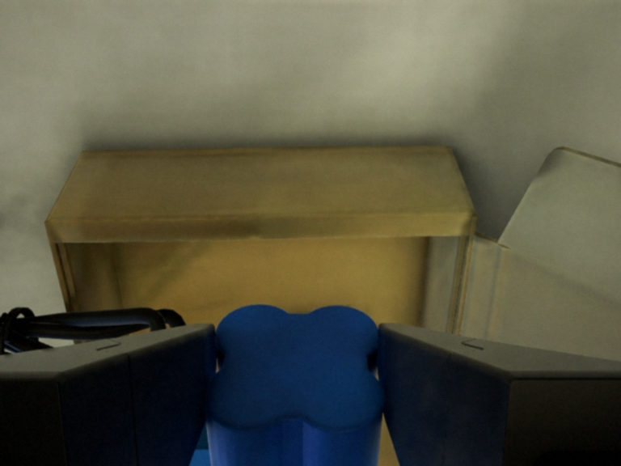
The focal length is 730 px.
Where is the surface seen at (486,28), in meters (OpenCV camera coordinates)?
(0.053, -0.062, 0.221)

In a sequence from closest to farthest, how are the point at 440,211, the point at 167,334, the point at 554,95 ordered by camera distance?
1. the point at 167,334
2. the point at 440,211
3. the point at 554,95

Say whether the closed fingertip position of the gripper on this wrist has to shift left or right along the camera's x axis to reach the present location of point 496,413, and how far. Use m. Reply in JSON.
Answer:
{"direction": "right", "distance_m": 0.022}

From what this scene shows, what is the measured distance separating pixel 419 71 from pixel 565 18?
46mm

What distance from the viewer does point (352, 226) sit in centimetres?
20.7

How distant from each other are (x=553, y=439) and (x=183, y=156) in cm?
17.5

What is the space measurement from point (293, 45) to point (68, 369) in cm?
16.0

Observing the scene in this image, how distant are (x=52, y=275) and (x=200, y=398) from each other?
0.512 ft

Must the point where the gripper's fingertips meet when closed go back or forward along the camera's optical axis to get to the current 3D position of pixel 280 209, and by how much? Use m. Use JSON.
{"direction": "forward", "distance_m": 0.055}

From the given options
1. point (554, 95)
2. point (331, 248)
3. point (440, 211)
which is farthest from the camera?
point (331, 248)

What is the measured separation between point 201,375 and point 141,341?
24 mm

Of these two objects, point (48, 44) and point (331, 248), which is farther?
point (331, 248)

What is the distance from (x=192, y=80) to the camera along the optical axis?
9.02 inches

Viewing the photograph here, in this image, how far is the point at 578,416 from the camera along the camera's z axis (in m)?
0.08

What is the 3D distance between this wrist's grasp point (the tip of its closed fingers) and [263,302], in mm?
124

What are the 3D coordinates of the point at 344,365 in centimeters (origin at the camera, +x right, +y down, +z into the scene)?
(0.7, 2.6, 14.5)

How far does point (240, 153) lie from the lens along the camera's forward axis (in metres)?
0.24

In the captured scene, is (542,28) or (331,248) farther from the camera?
(331,248)

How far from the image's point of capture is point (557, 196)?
0.599 feet

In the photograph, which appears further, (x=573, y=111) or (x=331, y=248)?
(x=331, y=248)

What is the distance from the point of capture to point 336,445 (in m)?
0.13

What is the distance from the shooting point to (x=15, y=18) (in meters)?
0.22

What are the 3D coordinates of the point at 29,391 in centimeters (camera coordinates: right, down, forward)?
(-3.0, 1.7, 7.9)

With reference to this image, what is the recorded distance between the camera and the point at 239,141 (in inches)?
9.49

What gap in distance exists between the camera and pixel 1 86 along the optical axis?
230 millimetres

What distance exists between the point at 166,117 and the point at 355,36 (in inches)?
2.60

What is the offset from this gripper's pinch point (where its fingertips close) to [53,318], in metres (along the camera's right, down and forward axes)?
(-0.077, 0.003, 0.066)
